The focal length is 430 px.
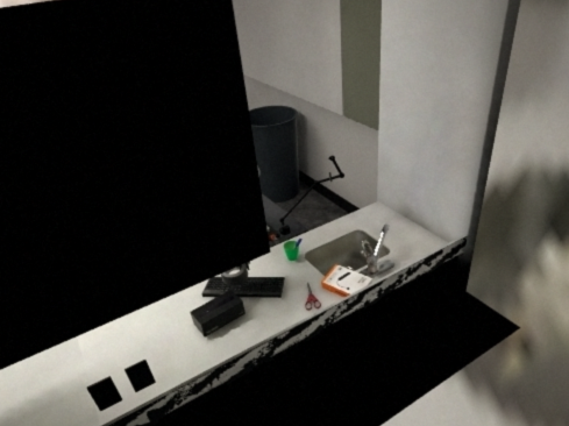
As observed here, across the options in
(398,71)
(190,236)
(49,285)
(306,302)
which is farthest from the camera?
(398,71)

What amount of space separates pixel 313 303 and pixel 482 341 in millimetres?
1420

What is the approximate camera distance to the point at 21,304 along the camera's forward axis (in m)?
1.048

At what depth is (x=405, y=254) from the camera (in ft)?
6.848

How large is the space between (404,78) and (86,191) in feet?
5.055

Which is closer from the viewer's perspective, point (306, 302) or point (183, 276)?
point (183, 276)

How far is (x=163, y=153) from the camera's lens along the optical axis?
3.528 feet

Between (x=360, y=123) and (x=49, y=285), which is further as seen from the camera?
(x=360, y=123)

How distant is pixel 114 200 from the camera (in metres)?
1.062

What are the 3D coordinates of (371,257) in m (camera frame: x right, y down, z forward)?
(0.395, 0.204, 1.926)

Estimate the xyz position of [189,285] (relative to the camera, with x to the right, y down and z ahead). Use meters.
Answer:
(-0.281, 0.217, 1.278)

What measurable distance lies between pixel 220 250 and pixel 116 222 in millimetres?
312

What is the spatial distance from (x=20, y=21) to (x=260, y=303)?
1.359 metres

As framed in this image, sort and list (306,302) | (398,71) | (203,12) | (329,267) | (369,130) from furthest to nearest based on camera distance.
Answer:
(369,130)
(329,267)
(398,71)
(306,302)
(203,12)

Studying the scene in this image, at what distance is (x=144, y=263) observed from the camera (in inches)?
46.18

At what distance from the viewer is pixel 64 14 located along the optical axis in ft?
2.844

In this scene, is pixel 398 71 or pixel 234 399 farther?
pixel 398 71

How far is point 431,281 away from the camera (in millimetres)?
2300

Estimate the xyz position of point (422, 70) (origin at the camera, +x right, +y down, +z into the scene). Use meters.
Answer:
(0.609, -0.622, 1.915)

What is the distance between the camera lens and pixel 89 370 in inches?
66.30

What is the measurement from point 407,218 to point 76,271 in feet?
5.709

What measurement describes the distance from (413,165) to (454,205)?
0.295 m

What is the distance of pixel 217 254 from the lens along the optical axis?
1.283 m
